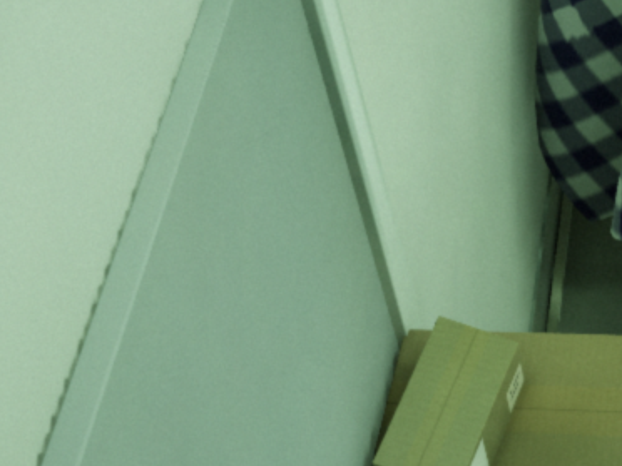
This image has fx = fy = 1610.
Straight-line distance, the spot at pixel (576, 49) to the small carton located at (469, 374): 0.96 m.
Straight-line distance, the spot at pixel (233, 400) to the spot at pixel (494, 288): 1.05 m.
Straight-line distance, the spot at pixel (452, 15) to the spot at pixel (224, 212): 0.82 m.
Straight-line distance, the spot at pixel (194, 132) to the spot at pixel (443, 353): 0.46 m.
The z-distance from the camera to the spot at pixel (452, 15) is 1.73 m.
